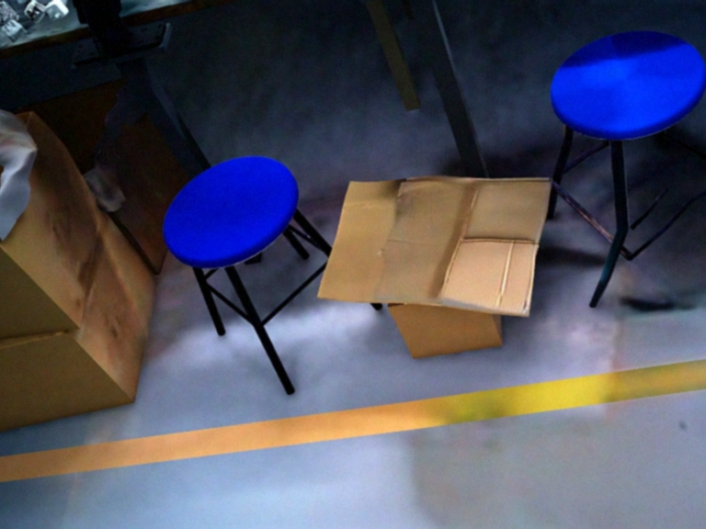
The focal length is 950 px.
Who is nearer to the camera, pixel (152, 458) or pixel (408, 75)?
(A) pixel (408, 75) (B) pixel (152, 458)
=> B
Give me the direct distance from pixel (152, 458) to the brown cardboard box seen at (492, 222).
(A) 3.0 ft (B) 1.7 ft
=> A
So how far away from us is the brown cardboard box seen at (492, 222) in this picture?
(A) 6.4 ft (B) 3.5 ft
=> A
What distance is pixel (34, 3) from the camera at?
(A) 13.2 ft (B) 48.2 ft (C) 25.2 ft (D) 6.9 ft
=> D
